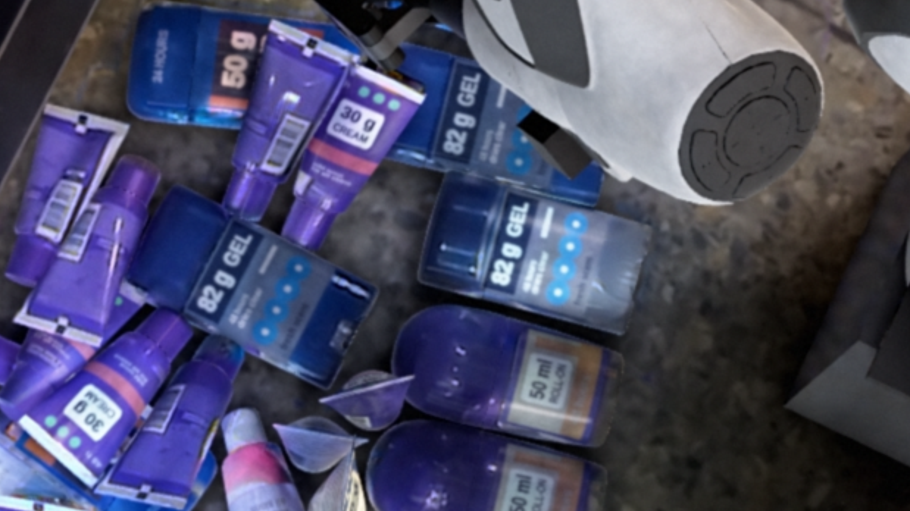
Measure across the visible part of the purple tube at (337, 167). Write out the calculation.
Real size: about 9.7 cm
Opposite edges: (292, 243), (391, 79)
Size in pixels = sqrt((391 - 292)^2 + (243 - 79)^2) = 192 px
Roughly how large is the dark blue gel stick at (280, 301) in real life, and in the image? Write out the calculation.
Real size: about 8.2 cm
Opposite edges: (207, 265), (352, 338)
Size in pixels = sqrt((352 - 207)^2 + (338 - 265)^2) = 162 px
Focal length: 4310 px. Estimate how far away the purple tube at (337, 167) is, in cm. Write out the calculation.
Depth = focal length * real size / size in pixels = 4310 * 9.7 / 192 = 217.7 cm
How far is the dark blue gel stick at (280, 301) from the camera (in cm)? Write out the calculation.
Depth = focal length * real size / size in pixels = 4310 * 8.2 / 162 = 218.2 cm
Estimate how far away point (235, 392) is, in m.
2.20
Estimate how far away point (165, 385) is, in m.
2.19
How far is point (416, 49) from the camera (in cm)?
221.7
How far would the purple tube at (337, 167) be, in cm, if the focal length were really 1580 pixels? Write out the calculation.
Depth = focal length * real size / size in pixels = 1580 * 9.7 / 192 = 79.8 cm
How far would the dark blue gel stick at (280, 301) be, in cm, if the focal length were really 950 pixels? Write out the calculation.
Depth = focal length * real size / size in pixels = 950 * 8.2 / 162 = 48.1 cm
